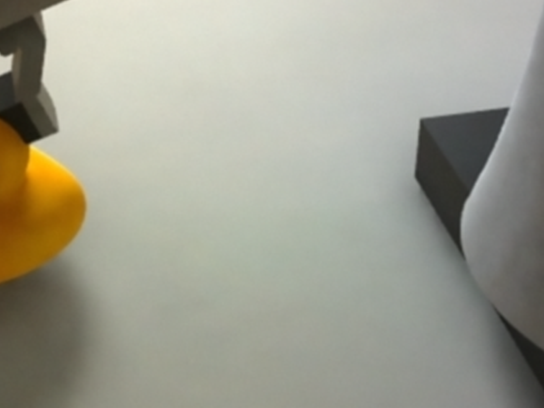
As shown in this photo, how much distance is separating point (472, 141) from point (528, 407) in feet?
0.338

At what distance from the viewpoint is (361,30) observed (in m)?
0.530

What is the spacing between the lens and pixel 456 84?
490mm

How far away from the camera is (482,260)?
347 millimetres

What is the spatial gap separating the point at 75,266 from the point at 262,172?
8.6cm

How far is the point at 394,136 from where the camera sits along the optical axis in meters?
0.457

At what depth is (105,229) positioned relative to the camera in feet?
1.330

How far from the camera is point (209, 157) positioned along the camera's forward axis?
0.444 meters

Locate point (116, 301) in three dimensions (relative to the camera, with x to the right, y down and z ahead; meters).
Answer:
(-0.051, 0.032, 0.374)

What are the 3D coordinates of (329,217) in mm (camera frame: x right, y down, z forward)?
(20, 5, 412)

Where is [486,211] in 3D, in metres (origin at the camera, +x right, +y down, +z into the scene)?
(0.064, 0.002, 0.350)

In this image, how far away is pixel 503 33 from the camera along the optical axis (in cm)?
52.7

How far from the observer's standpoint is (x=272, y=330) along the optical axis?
1.193 ft

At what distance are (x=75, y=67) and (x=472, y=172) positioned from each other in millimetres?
198

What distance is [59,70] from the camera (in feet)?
1.637
